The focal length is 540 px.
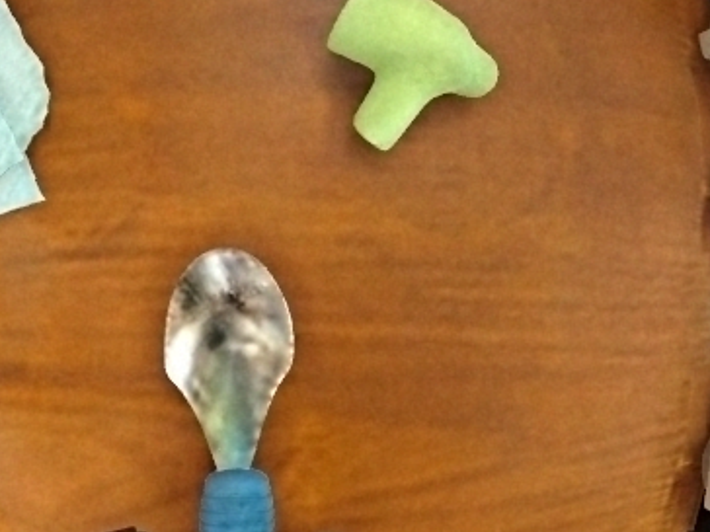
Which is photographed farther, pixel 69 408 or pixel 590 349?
pixel 590 349

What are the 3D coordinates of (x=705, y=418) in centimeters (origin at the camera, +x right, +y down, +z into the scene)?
(13.1, 4.9, 16.4)

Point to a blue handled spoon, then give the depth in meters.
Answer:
(250, 351), 0.131 meters

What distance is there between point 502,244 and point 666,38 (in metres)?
0.098

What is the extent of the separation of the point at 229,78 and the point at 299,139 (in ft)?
0.077

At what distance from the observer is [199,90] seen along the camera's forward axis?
12.7 cm

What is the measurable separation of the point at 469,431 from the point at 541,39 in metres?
0.114

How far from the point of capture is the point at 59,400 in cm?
12.4

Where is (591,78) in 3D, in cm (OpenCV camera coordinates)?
(7.3, -5.7, 14.7)

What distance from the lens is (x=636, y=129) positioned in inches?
5.94

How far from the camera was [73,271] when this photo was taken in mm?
123

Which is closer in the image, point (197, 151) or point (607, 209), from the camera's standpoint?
point (197, 151)

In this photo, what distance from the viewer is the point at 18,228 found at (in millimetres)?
119

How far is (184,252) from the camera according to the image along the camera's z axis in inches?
5.04

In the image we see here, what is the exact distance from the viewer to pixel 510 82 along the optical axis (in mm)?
142

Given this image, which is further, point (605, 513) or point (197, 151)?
point (605, 513)

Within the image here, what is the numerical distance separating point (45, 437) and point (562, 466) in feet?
0.504

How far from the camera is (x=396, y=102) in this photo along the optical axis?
4.78 inches
